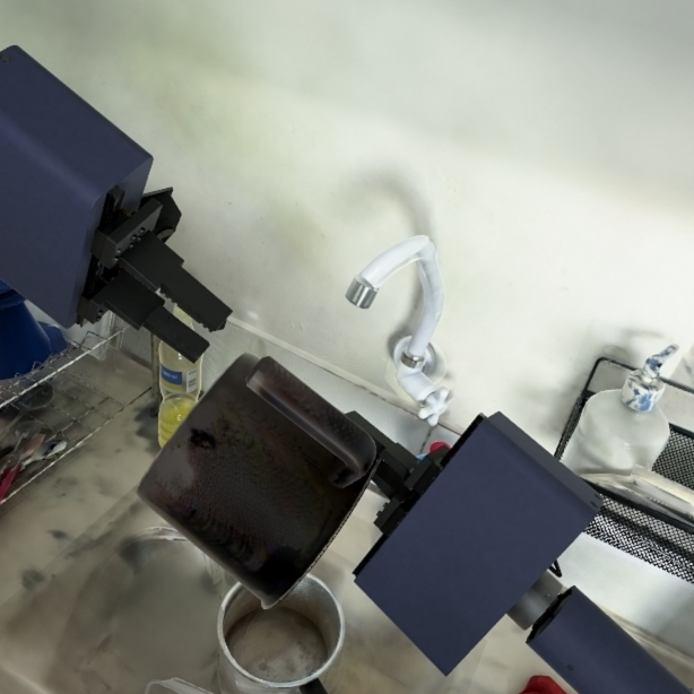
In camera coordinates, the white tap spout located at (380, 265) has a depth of 55.9 centimetres.
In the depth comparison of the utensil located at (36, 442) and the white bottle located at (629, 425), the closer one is the white bottle.
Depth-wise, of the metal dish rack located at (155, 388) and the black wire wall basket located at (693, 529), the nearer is the black wire wall basket.
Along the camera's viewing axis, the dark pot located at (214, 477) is 42.1 centimetres out.
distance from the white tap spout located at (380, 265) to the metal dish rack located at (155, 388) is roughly 56.9 centimetres
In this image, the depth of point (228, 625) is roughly 85.6 centimetres.
